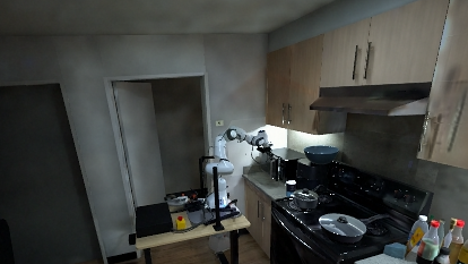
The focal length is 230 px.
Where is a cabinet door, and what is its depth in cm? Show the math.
Location: (401, 43)
Endpoints: (369, 31), (440, 41)
Apparent span = √((440 - 369)² + (41 - 31)²) = 72 px
Actual span ≈ 37.9 cm
Depth = focal length · actual span / apparent span = 230 · 37.9 / 72 = 121.1 cm
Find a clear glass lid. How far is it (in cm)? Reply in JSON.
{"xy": [300, 193], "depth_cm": 186.3}
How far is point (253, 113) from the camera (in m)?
2.662
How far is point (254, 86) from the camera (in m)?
2.574
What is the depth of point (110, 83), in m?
2.236
